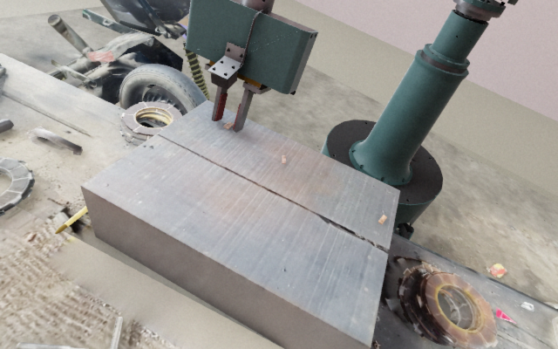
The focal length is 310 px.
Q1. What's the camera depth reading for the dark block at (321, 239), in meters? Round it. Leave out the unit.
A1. 0.34

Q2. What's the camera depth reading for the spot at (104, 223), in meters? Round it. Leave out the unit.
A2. 0.35

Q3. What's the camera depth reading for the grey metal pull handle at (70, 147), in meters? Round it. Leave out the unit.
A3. 0.46

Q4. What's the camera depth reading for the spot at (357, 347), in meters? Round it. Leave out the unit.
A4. 0.28

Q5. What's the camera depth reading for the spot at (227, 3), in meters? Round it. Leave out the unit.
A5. 0.35

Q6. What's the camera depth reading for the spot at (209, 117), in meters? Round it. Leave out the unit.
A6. 0.46

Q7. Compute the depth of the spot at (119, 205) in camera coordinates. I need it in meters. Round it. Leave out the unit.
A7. 0.32

